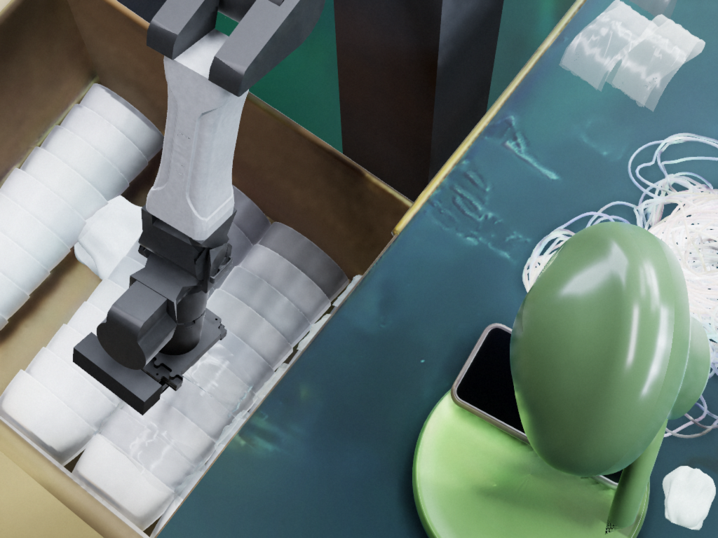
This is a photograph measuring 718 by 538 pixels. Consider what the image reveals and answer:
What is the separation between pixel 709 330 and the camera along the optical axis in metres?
1.12

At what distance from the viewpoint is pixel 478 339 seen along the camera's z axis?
1107 millimetres

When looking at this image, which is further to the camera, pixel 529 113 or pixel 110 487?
pixel 110 487

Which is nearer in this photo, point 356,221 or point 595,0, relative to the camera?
point 595,0

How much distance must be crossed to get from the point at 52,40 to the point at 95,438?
1.541 feet

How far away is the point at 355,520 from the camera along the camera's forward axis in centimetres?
107.4

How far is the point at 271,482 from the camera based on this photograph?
42.82 inches

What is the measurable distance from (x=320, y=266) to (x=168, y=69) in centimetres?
50.4

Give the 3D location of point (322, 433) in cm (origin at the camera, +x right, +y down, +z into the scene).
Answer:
(-3.1, 14.2, 110.3)

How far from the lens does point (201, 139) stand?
3.447 feet

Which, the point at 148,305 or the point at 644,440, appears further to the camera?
the point at 148,305

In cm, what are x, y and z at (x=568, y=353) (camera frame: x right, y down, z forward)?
(13.8, 5.6, 84.4)

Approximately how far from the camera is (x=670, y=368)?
2.685 feet

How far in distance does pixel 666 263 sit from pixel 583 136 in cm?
38.3

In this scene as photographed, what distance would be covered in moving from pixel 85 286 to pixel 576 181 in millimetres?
689

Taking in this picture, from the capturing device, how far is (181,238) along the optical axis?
114.3 cm

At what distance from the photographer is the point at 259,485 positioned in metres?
1.09

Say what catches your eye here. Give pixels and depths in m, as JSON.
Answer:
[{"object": "translucent plastic packaging", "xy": [644, 62], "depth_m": 1.210}, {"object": "green desk appliance", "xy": [622, 354], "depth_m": 0.818}]
